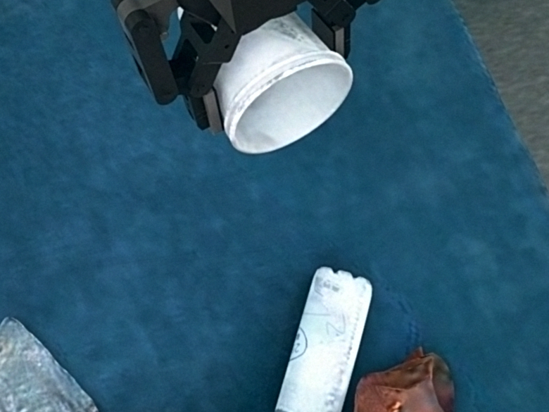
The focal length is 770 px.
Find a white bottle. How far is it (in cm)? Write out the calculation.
Pixel: (324, 391)
Edges: (288, 364), (349, 380)
Size in the image = √((349 − 288)² + (380 − 364)²) = 63 px
True size ≈ 4.3 cm
Depth = focal length × true size ÷ size in the image = 770 × 4.3 ÷ 63 = 52.6 cm
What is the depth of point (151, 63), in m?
0.354
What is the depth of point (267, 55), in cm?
38.7
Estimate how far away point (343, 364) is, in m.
0.522
